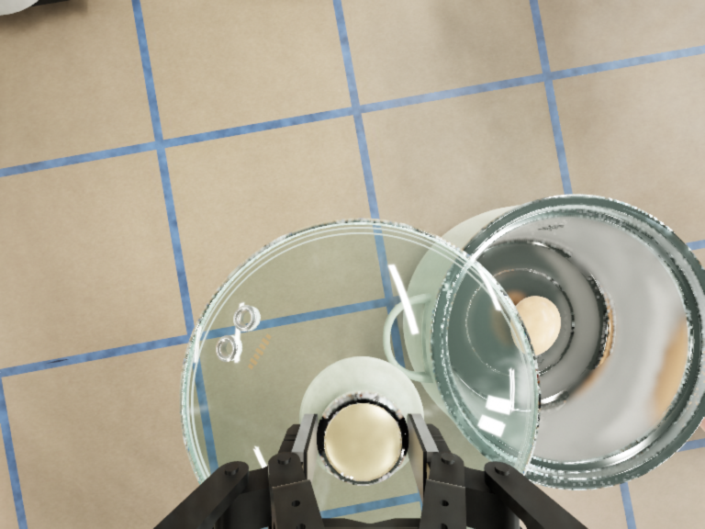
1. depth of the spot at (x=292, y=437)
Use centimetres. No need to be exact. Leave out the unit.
15
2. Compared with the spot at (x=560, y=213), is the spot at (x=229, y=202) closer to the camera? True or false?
False
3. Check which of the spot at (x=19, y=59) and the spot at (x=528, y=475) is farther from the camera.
spot at (x=19, y=59)
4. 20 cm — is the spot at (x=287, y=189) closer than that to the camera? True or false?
False
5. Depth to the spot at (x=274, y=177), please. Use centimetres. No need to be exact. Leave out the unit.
38
